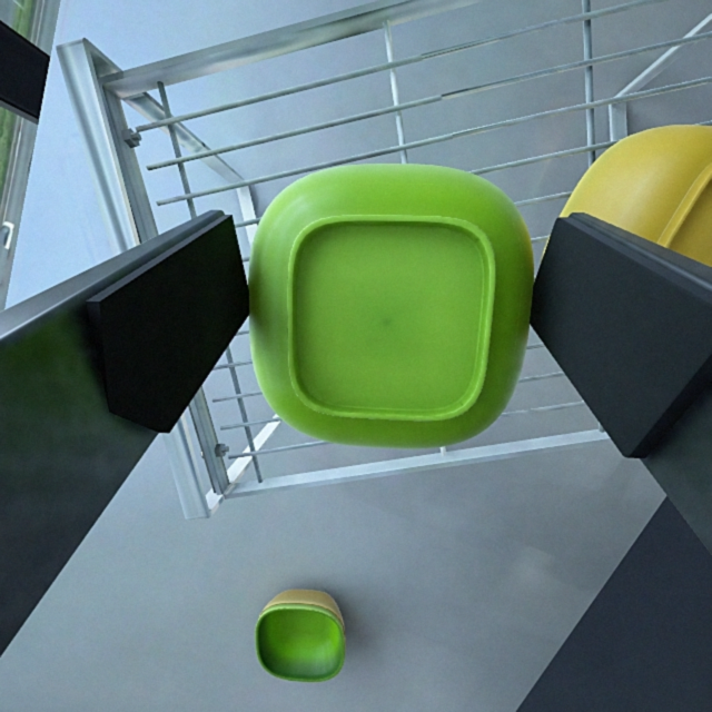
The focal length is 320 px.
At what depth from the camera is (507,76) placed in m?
0.267

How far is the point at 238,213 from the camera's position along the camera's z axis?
11.83 inches

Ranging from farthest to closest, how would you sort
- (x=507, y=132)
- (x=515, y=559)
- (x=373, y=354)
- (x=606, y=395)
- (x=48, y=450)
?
(x=515, y=559) → (x=507, y=132) → (x=373, y=354) → (x=606, y=395) → (x=48, y=450)

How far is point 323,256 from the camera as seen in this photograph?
0.078m

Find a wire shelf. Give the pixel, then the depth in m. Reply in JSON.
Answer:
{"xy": [111, 151], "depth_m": 0.131}

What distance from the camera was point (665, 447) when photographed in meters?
0.052

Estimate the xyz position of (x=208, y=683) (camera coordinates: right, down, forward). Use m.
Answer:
(-0.187, 0.417, 0.411)

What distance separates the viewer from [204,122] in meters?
0.288

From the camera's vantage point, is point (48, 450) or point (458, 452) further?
point (458, 452)

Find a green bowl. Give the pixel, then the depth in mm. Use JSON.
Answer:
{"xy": [339, 322], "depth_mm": 81}

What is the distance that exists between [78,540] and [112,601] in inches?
20.20

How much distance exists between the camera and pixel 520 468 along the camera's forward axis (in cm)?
33.2

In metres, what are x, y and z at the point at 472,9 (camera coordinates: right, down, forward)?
(0.094, -0.279, 0.260)

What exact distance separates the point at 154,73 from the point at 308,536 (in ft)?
1.295

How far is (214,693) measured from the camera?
0.414m

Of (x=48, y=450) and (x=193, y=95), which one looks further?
(x=193, y=95)

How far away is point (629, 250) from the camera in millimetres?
60

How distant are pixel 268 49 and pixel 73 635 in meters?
0.642

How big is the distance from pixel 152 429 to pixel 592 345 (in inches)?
3.45
